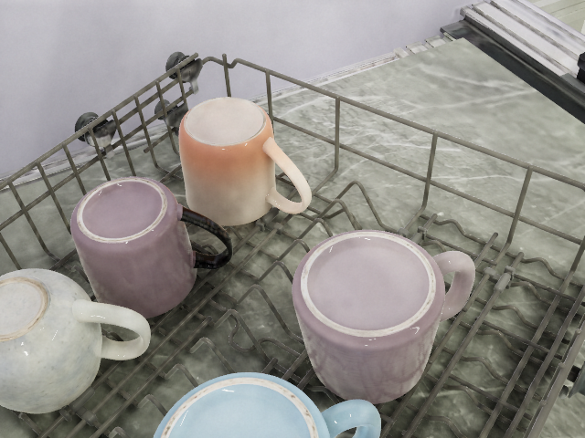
Of the grey wire dish rack at (x=92, y=133) and the cream white mug at (x=53, y=352), the more distant from the viewpoint is the grey wire dish rack.
Measured from the camera, the closer of the mauve cup at (x=354, y=304) and the purple cup at (x=154, y=275) is the mauve cup.
In camera coordinates, the point at (x=103, y=399) has a depth of 0.462 meters.
